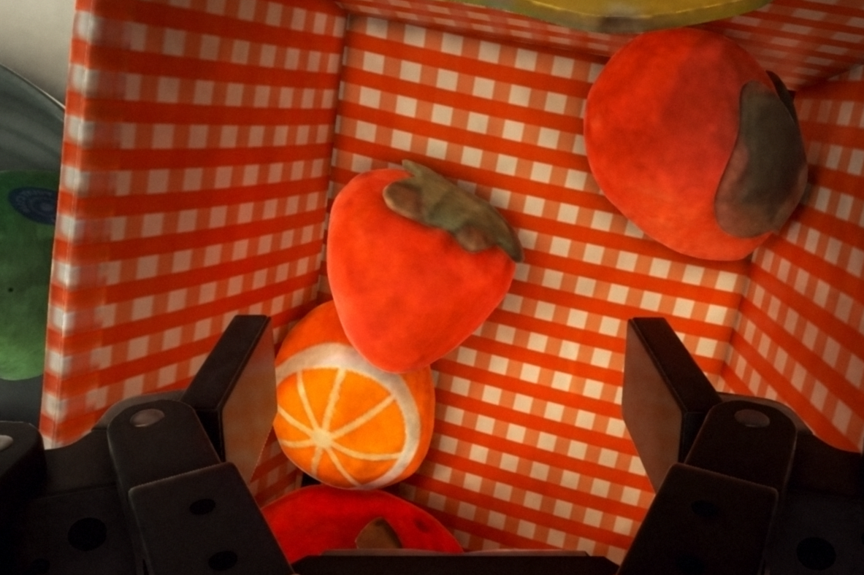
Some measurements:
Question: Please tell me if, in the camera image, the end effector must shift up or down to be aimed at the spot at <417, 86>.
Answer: up

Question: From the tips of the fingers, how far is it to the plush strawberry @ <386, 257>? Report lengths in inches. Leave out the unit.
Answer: 1.5

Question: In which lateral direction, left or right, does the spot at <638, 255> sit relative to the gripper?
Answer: right

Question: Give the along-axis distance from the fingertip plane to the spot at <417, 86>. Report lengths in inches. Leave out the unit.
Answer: 3.5

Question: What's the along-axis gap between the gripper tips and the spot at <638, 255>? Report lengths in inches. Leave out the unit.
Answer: 2.9

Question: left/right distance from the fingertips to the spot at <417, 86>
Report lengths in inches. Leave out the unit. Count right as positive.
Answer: -0.4

